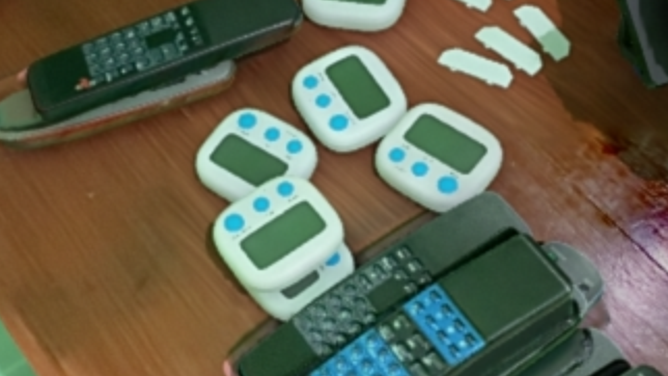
What's the distance to the black remote at (503, 306) from the camera position, in mm?
594

Could you tell me how far apart the black remote at (503, 306) and the white timer at (279, 223) really are, in mm?
151

To grasp the white timer at (279, 223), what opening width is needed, in mm?
73

